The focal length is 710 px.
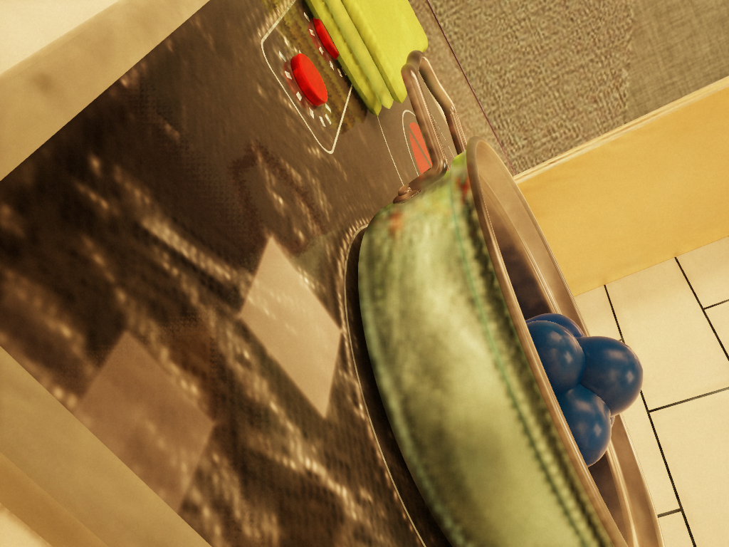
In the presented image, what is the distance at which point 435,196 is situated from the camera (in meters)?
0.13

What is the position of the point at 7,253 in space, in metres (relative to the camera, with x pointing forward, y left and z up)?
(0.064, 0.032, 0.002)

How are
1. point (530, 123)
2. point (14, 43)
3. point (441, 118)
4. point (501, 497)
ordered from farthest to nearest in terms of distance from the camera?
point (530, 123), point (441, 118), point (501, 497), point (14, 43)

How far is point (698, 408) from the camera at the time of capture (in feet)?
0.93

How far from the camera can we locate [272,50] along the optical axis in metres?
0.15

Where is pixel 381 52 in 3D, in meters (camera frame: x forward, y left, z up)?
(0.193, -0.005, 0.060)

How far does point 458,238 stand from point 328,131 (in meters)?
0.06

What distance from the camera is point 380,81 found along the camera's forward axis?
0.20 meters

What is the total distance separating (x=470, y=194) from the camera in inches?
4.83

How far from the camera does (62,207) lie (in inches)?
2.86

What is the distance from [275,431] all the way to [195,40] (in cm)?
6.7

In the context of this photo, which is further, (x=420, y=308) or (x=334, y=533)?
(x=420, y=308)

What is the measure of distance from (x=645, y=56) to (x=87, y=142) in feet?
1.38

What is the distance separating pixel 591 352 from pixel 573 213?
0.21 m

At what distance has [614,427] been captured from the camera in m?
0.18

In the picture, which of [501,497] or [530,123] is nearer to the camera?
[501,497]

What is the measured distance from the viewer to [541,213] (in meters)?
0.35
